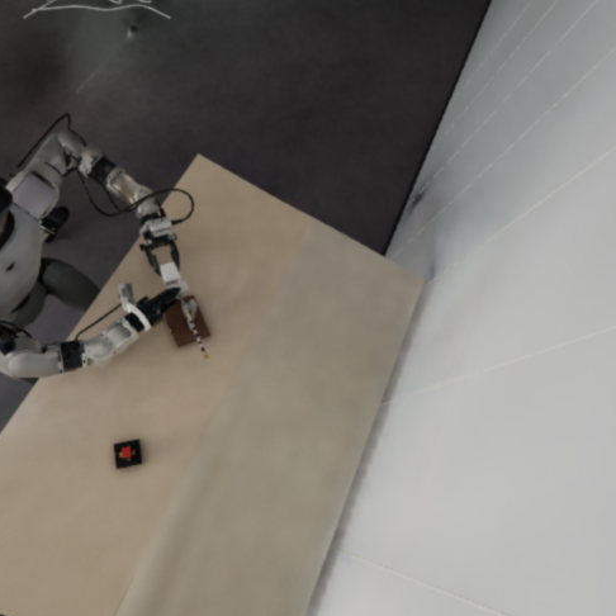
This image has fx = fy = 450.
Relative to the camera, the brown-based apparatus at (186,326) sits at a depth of 117.2 centimetres.
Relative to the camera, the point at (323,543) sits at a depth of 110.5 centimetres.
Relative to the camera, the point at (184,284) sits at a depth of 108.5 centimetres.
